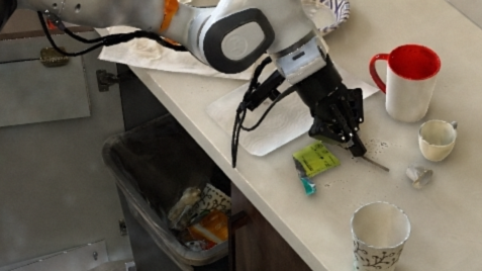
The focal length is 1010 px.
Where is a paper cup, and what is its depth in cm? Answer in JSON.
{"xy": [385, 244], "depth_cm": 154.0}
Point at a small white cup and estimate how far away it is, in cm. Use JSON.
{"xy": [439, 138], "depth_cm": 170.7}
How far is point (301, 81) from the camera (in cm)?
160.0
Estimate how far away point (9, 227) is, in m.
2.34
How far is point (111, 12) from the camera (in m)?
1.50
